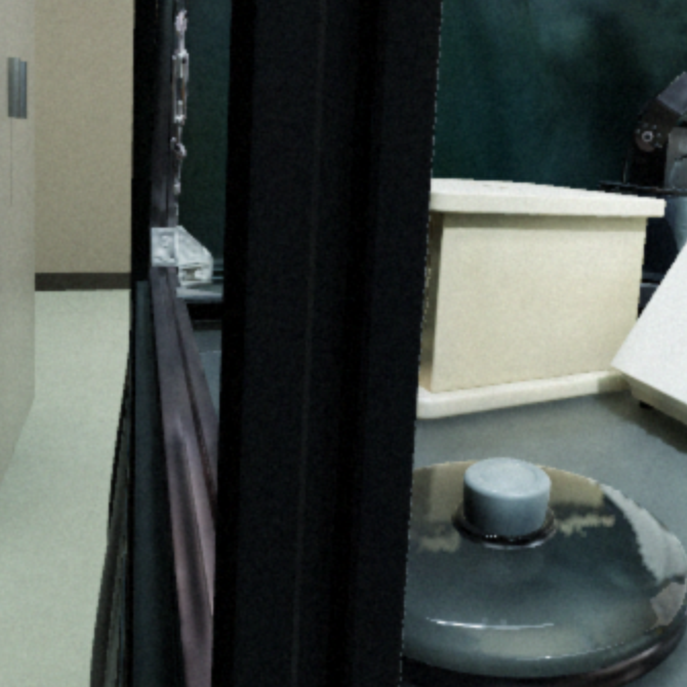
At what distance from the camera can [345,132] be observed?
81 mm

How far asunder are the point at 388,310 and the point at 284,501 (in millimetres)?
23

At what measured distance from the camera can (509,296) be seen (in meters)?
0.357

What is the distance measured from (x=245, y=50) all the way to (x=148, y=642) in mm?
177

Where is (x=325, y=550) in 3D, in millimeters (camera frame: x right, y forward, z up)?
(-1, 94, -24)

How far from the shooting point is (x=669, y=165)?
23.04 inches

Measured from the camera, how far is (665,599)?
191 millimetres

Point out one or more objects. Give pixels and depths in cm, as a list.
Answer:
- dark pot lid [495, 605]: 18.9 cm

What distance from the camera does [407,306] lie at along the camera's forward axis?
0.268ft

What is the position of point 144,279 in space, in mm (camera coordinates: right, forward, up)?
(-168, 691, 61)

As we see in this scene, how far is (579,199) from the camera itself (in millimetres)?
349

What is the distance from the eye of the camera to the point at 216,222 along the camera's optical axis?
0.691 metres

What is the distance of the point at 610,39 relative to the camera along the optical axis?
787 millimetres
